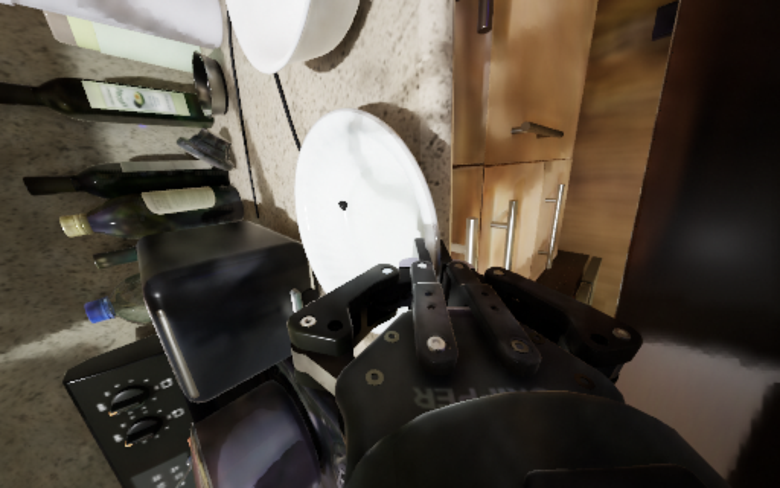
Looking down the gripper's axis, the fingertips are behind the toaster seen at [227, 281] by 7.8cm.
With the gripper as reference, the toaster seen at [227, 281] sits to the left.
